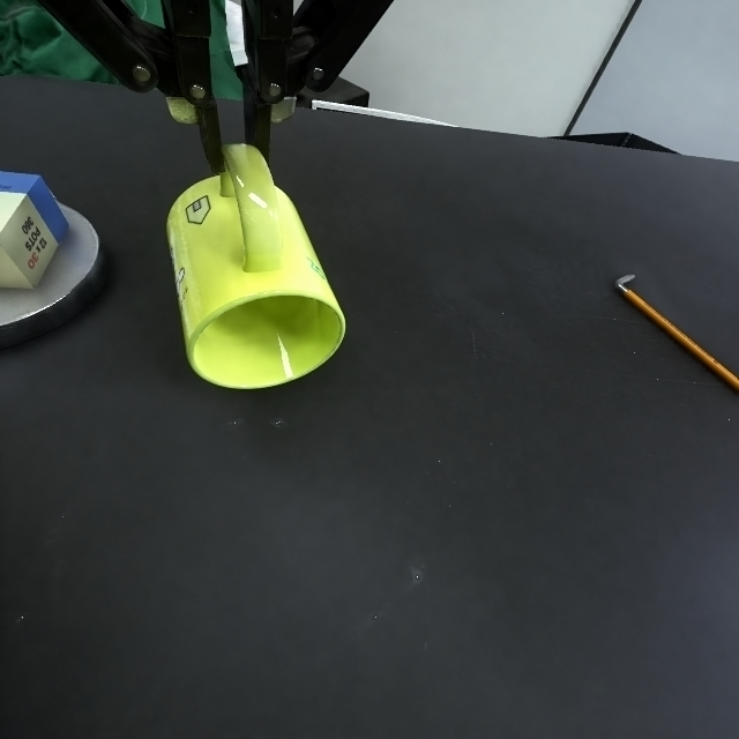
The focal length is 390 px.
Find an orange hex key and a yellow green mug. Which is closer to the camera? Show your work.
Orange hex key: pixel (734, 385), depth ~ 34.6 cm
Yellow green mug: pixel (231, 222), depth ~ 19.9 cm
Comparison: 19.9 < 34.6
Answer: yellow green mug
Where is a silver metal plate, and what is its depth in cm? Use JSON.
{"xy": [56, 296], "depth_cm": 27.0}
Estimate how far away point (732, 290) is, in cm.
43.9
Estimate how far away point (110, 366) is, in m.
0.269
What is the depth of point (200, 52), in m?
0.138
